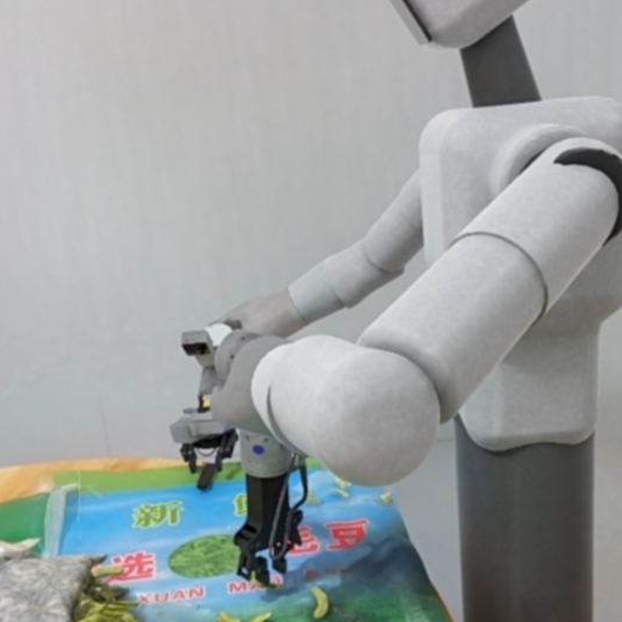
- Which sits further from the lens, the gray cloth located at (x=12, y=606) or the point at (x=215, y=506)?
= point at (x=215, y=506)
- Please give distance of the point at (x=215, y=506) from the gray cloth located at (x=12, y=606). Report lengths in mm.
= 398
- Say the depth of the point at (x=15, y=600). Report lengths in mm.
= 739
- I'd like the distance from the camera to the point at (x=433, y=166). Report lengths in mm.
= 859
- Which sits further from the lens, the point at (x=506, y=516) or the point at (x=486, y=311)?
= point at (x=506, y=516)
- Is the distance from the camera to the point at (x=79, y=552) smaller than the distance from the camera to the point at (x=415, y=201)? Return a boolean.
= true
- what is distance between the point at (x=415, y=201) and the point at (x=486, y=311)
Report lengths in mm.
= 666
